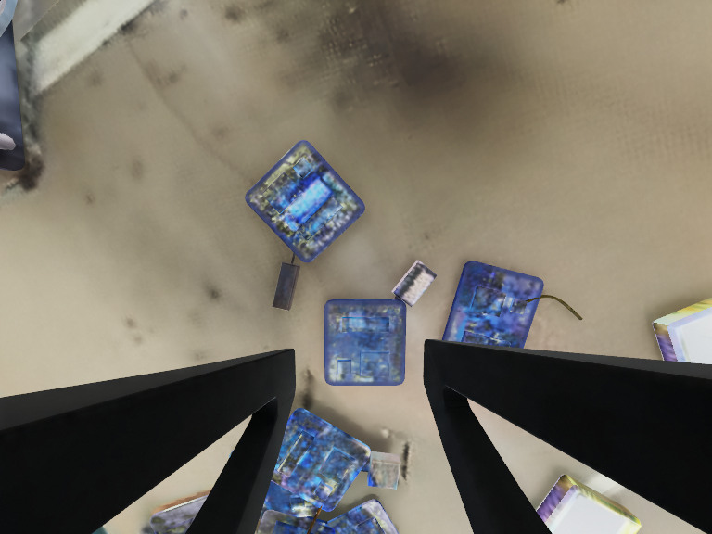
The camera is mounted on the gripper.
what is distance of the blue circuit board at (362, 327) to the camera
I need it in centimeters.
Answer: 7.4 centimeters
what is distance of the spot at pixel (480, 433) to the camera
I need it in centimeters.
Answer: 4.4 centimeters
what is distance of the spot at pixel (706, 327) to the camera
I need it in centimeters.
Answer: 7.3 centimeters
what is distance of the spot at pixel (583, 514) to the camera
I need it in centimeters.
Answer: 7.8 centimeters
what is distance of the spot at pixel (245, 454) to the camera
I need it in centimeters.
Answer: 4.3 centimeters
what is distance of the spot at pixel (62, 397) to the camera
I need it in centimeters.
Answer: 1.8 centimeters
